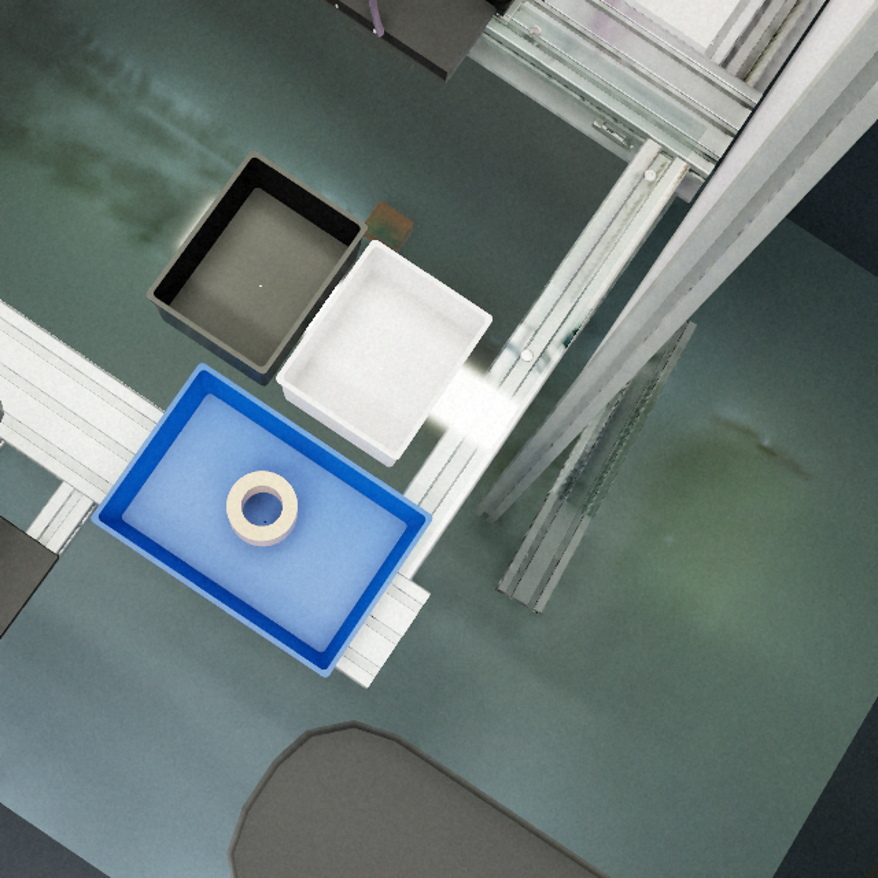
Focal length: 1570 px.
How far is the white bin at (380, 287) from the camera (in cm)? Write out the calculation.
Actual size ≈ 14.2 cm
Edge pixels: (330, 428), (432, 277)
Size in the image = √((432 − 330)² + (428 − 277)²) = 182 px
Distance = focal length × actual size / size in the image = 1570 × 14.2 / 182 = 122.5 cm
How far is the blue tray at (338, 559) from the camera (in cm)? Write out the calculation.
Actual size ≈ 22.2 cm
Edge pixels: (144, 440), (380, 597)
Size in the image = √((380 − 144)² + (597 − 440)²) = 283 px
Distance = focal length × actual size / size in the image = 1570 × 22.2 / 283 = 123.2 cm
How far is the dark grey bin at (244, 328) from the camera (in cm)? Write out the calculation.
Actual size ≈ 15.0 cm
Edge pixels: (202, 345), (312, 188)
Size in the image = √((312 − 202)² + (345 − 188)²) = 192 px
Distance = focal length × actual size / size in the image = 1570 × 15.0 / 192 = 122.7 cm
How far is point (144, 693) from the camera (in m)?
1.947
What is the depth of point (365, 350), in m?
1.273
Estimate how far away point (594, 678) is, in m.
1.998
